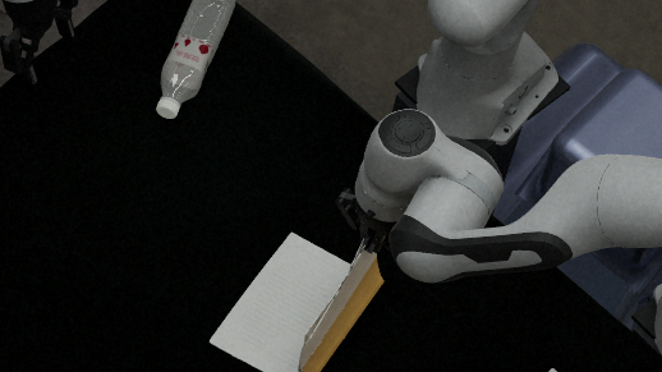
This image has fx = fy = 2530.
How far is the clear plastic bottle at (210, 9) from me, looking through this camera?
The camera is 12.2 ft from the clear plastic bottle at (210, 9).
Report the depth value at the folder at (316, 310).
It's roughly 11.6 ft from the lens.
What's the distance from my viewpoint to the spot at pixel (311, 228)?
Depth: 11.8 ft.
